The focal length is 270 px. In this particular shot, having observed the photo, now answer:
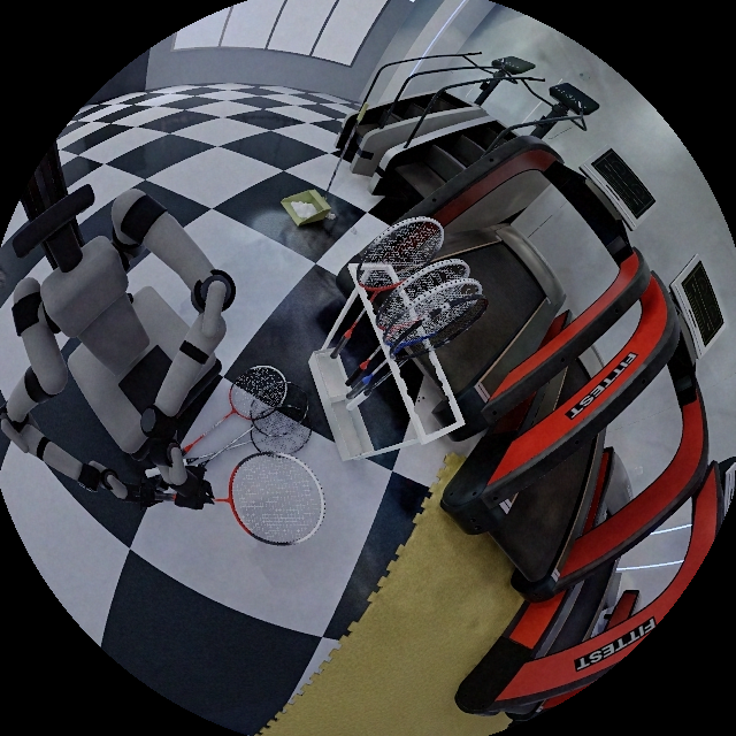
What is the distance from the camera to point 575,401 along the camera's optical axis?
85.4 cm

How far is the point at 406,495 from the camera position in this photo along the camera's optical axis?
3.473ft

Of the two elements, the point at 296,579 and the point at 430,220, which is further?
the point at 296,579

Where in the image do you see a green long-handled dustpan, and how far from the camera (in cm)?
[317, 201], 148.7 cm

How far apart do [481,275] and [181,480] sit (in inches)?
67.97

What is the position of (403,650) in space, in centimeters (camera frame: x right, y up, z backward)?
(15.6, -125.8, -70.0)

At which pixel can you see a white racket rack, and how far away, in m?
(355, 446), 1.060 m

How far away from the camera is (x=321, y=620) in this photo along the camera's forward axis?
0.690 meters

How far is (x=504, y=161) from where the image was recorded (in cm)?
83.4

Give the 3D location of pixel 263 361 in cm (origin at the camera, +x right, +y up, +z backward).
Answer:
(-43.0, 2.6, -104.6)

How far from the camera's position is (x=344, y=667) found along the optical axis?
589 mm

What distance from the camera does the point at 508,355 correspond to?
4.049 feet

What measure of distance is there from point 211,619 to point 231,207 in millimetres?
2086

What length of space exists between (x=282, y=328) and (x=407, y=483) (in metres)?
0.882

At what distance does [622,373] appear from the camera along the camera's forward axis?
2.272ft

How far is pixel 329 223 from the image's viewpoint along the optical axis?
61.92 inches

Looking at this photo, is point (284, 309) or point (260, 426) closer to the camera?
point (260, 426)

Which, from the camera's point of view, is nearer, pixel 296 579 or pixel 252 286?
pixel 296 579

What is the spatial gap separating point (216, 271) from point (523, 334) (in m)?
1.540
